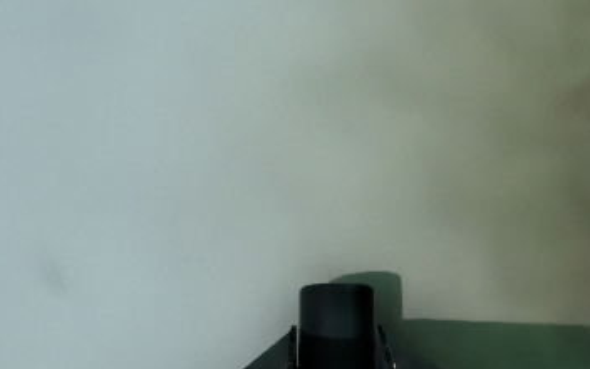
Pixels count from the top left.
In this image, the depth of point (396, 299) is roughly 15.0 centimetres.
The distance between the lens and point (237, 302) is 15.2 centimetres.
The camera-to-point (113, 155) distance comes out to 15.8 centimetres.
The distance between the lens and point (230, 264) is 15.3 centimetres.
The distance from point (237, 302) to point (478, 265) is 3.6 centimetres.
